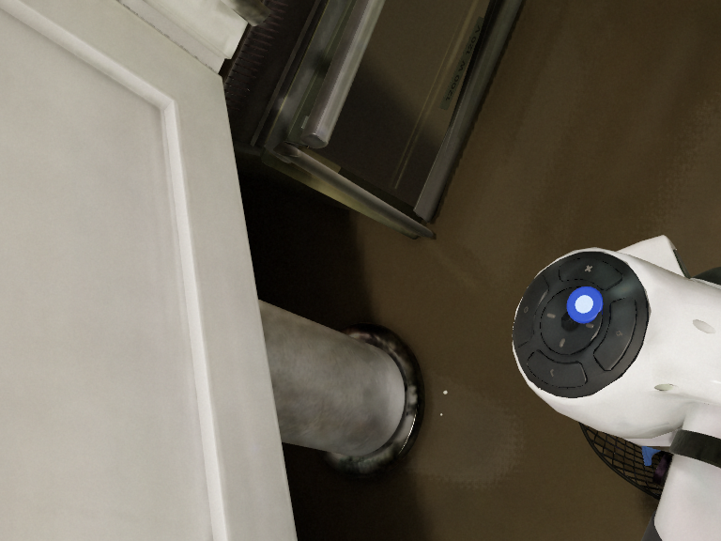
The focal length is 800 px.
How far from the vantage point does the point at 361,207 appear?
2.910 ft

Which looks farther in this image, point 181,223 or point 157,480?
point 181,223

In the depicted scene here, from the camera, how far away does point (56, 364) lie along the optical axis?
1.120 feet

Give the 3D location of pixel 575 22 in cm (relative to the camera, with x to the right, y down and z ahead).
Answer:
(25.0, -28.9, 94.8)

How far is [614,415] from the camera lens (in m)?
0.373

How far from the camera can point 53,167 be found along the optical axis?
39.2 cm

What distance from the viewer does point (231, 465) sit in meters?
0.397

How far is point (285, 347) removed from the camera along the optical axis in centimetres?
73.3

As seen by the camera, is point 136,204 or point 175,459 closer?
point 175,459

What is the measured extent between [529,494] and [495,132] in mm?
415

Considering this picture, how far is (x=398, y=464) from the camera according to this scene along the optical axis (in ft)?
2.946

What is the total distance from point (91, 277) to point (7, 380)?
7.8 centimetres

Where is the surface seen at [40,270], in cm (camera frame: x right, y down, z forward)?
(-14.4, 0.0, 35.7)

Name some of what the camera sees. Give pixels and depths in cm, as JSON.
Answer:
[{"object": "black mesh basket", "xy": [603, 455], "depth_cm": 67.8}]

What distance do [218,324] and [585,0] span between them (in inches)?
27.74

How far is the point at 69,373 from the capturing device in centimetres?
34.6

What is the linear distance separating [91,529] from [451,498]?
0.585 m

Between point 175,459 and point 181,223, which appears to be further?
point 181,223
